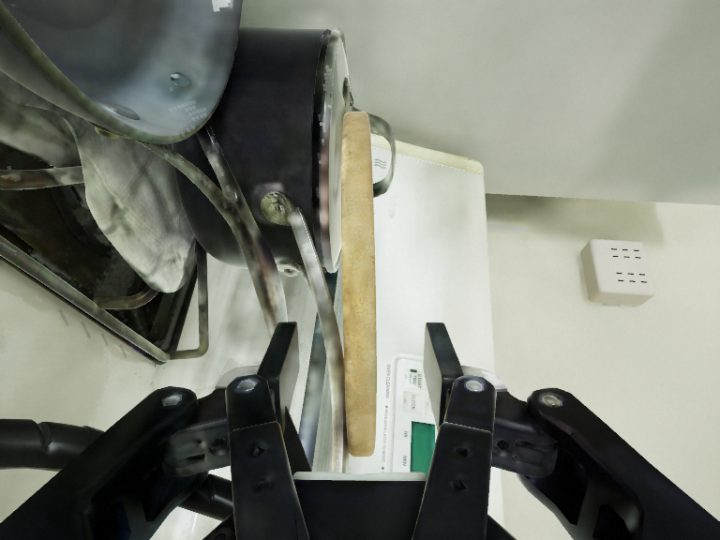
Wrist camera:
### What's the distance to the grate at pixel (23, 261) from the camera position in m? Round it. Digits only.
0.19

### How far is the spot at pixel (182, 257) from where the picture was taken in m? Round it. Digits only.
0.27

### Let me check the distance from the grate at pixel (23, 261) to the round wooden board at pixel (358, 188). Use m. Round it. Digits only.
0.16

